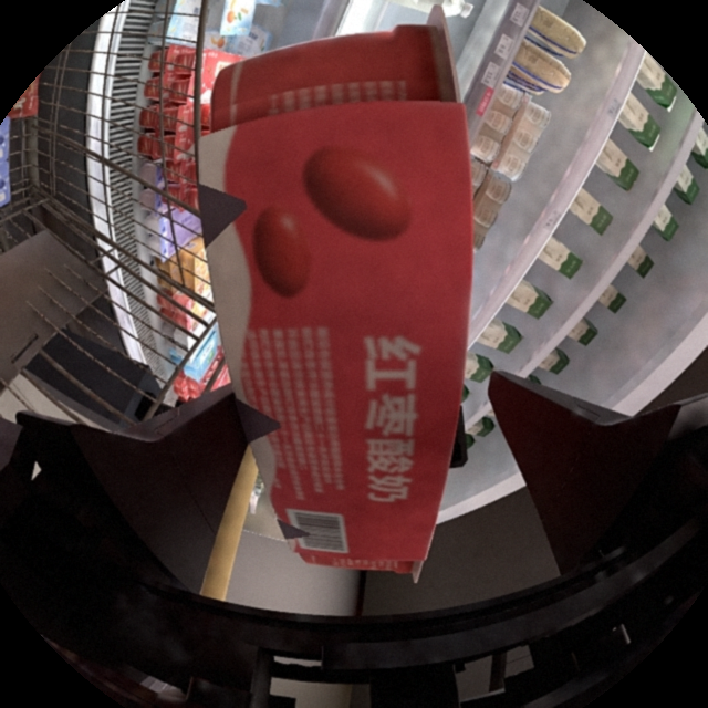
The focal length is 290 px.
Can you tell how far pixel (x=446, y=343) is from the camera?
1. 146mm 2. 67mm
2
Work out how far pixel (x=335, y=458) is from the camera's viewpoint.
1. 183mm 2. 86mm
2
For this photo, is pixel (x=346, y=343) or the shopping cart located at (x=48, y=303) closer to the camera?
1. pixel (x=346, y=343) 2. the shopping cart located at (x=48, y=303)
1
Does pixel (x=544, y=329) appear deeper in the image than pixel (x=177, y=77)?
1. Yes 2. No
1
Which lies at a shorter distance from the camera: pixel (x=562, y=443) or pixel (x=245, y=434)?
1. pixel (x=562, y=443) 2. pixel (x=245, y=434)
1
Distance, the shopping cart located at (x=48, y=303) to pixel (x=562, y=443)?
1. 89mm 2. 405mm 3. 190mm
2
How much distance lies between pixel (x=335, y=458) and pixel (x=177, y=77), point to point?
1. 718mm 2. 181mm 3. 360mm 4. 91mm
1
